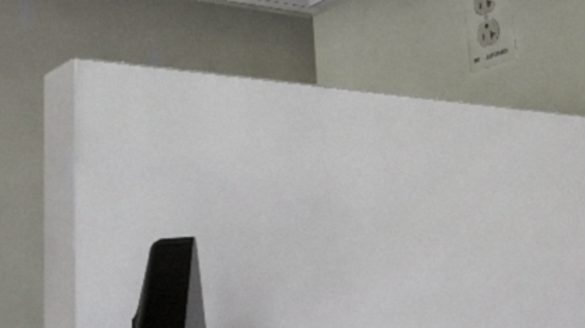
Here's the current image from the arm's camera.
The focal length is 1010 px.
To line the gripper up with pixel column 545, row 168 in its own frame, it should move 58 mm right and 44 mm down.
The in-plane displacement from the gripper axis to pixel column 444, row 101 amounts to 23 mm right and 18 mm down.
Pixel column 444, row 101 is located 133 mm from the end effector's fingertips.
